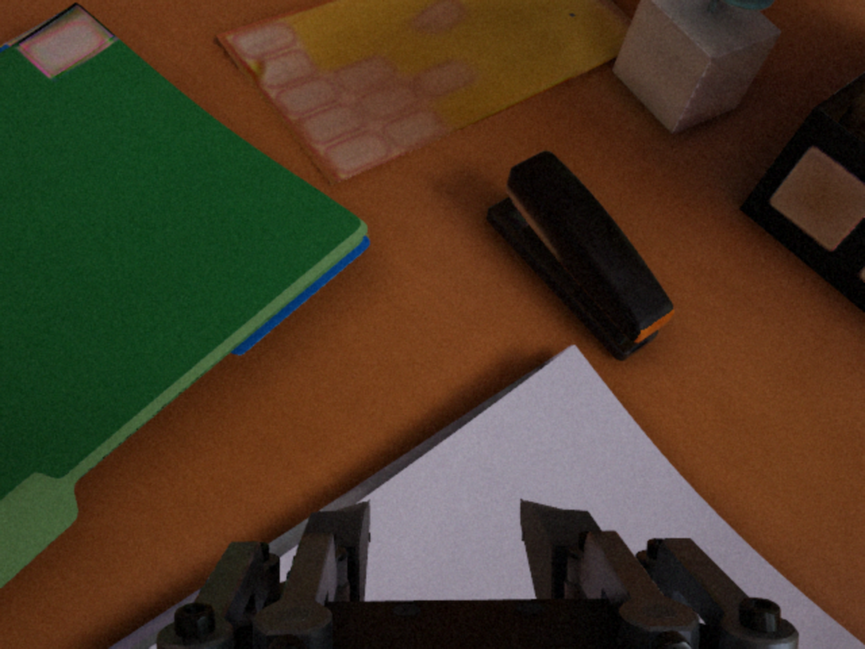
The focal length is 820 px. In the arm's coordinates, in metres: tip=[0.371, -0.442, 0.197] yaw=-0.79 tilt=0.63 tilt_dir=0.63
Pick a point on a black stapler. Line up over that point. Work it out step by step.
Black stapler: pixel (553, 225)
Spot straight below the gripper: (393, 621)
Offset right in the image ≈ 0.083 m
Offset up in the image ≈ 0.202 m
Image right, in the arm's axes = (cos(yaw), sin(yaw)) = (cos(-0.79), sin(-0.79)) = (0.704, -0.710)
Image up, in the arm's axes = (-sin(yaw), cos(yaw)) = (0.710, 0.704)
Move = offset right × image right + offset up × image up = 0.083 × (0.704, -0.710) + 0.202 × (0.710, 0.704) = (0.202, 0.083) m
New position = tip + move = (0.371, -0.442) + (0.202, 0.083) = (0.573, -0.359) m
Distance to move = √(0.202² + 0.083²) = 0.218 m
Lined up before the move (within 0.02 m)? 0.218 ≥ 0.02, so no
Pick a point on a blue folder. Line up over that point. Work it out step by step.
Blue folder: pixel (358, 248)
Spot straight below the gripper: (393, 621)
Offset right in the image ≈ -0.021 m
Offset up in the image ≈ 0.190 m
Image right, in the arm's axes = (cos(yaw), sin(yaw)) = (cos(-0.79), sin(-0.79)) = (0.704, -0.710)
Image up, in the arm's axes = (-sin(yaw), cos(yaw)) = (0.710, 0.704)
Move = offset right × image right + offset up × image up = -0.021 × (0.704, -0.710) + 0.190 × (0.710, 0.704) = (0.120, 0.149) m
New position = tip + move = (0.371, -0.442) + (0.120, 0.149) = (0.491, -0.293) m
Distance to move = √(0.120² + 0.149²) = 0.191 m
Lined up before the move (within 0.02 m)? 0.191 ≥ 0.02, so no
